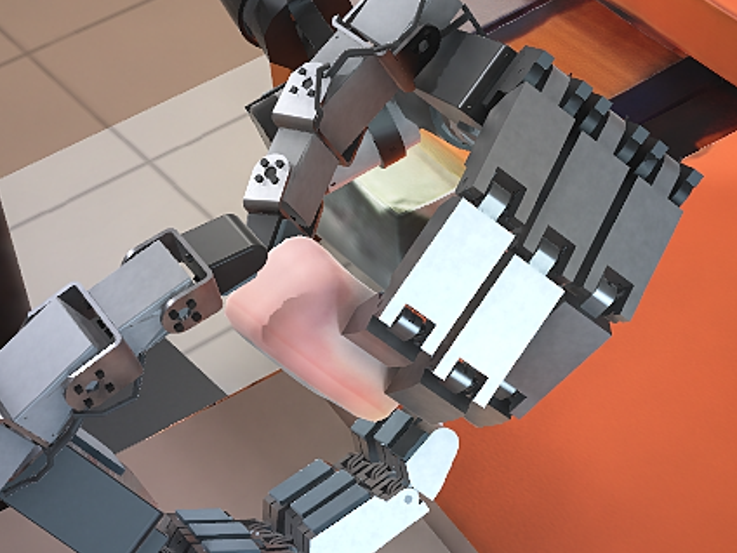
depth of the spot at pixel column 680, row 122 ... 200.5 centimetres.
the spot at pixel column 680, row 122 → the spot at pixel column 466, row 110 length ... 132.8 centimetres.
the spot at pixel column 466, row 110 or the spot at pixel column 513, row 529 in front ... The spot at pixel column 466, row 110.
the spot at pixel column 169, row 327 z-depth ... 66.8 centimetres.
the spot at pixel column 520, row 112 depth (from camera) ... 68.2 centimetres.
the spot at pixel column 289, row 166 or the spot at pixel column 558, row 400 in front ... The spot at pixel column 289, row 166.
